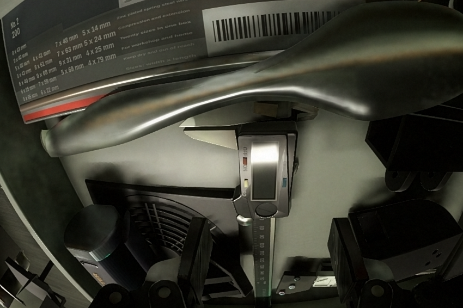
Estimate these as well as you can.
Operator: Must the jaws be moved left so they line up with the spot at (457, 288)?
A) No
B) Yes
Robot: A)
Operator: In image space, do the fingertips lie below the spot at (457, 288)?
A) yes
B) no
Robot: B)
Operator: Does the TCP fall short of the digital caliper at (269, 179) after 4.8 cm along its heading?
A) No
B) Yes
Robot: A)
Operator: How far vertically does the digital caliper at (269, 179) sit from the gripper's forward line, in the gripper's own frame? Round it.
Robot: Up: 1 cm
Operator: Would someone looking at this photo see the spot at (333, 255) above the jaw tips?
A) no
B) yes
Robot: A)
